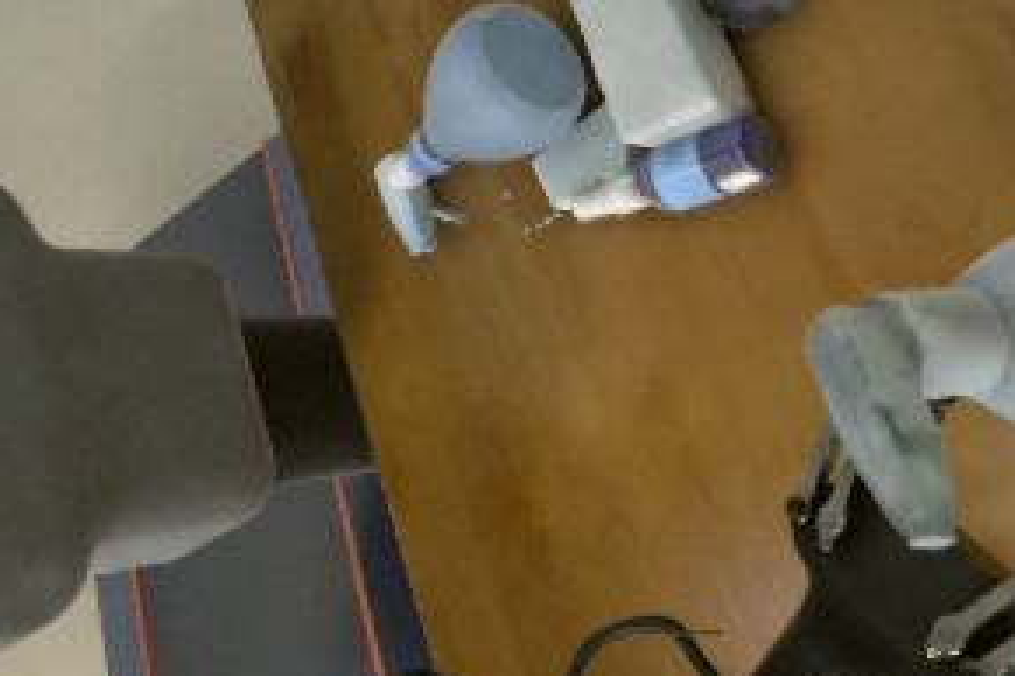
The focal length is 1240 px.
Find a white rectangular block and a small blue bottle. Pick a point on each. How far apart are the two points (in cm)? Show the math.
White rectangular block: pixel (656, 78), depth ≈ 66.6 cm
Small blue bottle: pixel (729, 155), depth ≈ 64.0 cm
Gap across the image ≈ 5.3 cm
Depth gap = 66.6 - 64.0 = 2.6 cm
Total distance = √(gap across the image² + depth gap²) = √(5.3² + 2.6²) = 5.9 cm
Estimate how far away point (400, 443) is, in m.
0.843
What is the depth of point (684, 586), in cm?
68.0
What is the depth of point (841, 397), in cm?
31.3
